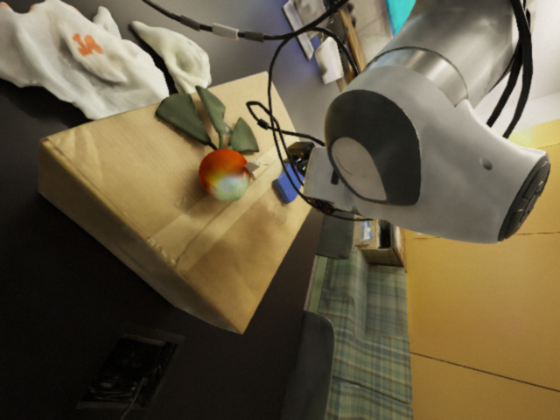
Q: Note to self: check how much farther the surface at column 129, row 49 is from the camera than the surface at column 539, row 189.
A: 281mm.
Q: Which is the far one, the surface at column 175, row 381 or the crumpled cloth seen at column 186, row 70?
A: The crumpled cloth seen at column 186, row 70.
Q: Now find how far the crumpled cloth seen at column 186, row 70 is from the surface at column 129, row 49.
A: 164mm.
Q: Check which of the surface at column 103, row 217 and the surface at column 134, row 330 is farther from the camera.
A: The surface at column 134, row 330.
Q: In this picture, how far from the camera is the surface at column 109, row 386?
A: 406mm.
Q: camera to the surface at column 272, row 255 distance pls
A: 412mm.
